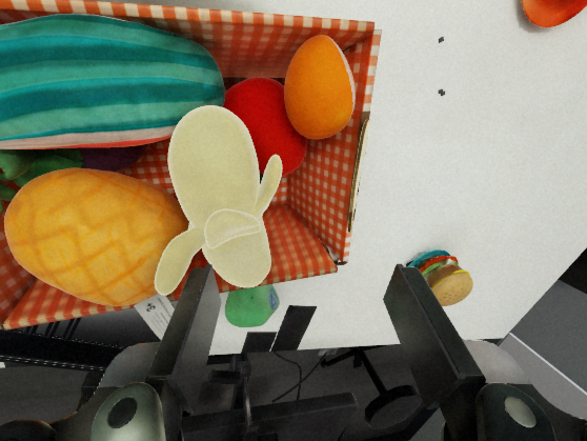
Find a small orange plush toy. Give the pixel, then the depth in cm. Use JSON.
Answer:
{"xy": [316, 87], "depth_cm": 13.6}

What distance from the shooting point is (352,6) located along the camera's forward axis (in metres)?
0.22

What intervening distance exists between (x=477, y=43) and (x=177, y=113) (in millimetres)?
323

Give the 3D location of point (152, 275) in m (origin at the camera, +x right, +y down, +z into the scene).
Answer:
(-0.089, 0.034, 0.148)

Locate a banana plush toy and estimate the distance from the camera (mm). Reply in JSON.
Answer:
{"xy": [220, 200], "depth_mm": 137}

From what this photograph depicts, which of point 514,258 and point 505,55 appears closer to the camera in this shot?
point 505,55

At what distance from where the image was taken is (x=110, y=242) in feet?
0.42

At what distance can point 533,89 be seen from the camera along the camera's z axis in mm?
323

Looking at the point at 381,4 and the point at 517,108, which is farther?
the point at 517,108

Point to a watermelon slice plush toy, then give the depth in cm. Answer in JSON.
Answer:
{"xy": [46, 100], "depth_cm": 9.5}

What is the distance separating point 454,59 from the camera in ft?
0.90

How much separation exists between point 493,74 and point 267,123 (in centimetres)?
30.0

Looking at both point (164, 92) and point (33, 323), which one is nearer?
point (164, 92)

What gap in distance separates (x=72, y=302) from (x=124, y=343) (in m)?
0.18

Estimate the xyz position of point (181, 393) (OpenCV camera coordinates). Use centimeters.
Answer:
(-2.8, 4.3, 5.9)

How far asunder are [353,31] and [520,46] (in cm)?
28.1

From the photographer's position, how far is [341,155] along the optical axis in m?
0.19

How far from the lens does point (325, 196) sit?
22.0 cm

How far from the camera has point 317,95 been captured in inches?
5.42

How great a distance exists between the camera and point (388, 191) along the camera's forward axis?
12.94 inches
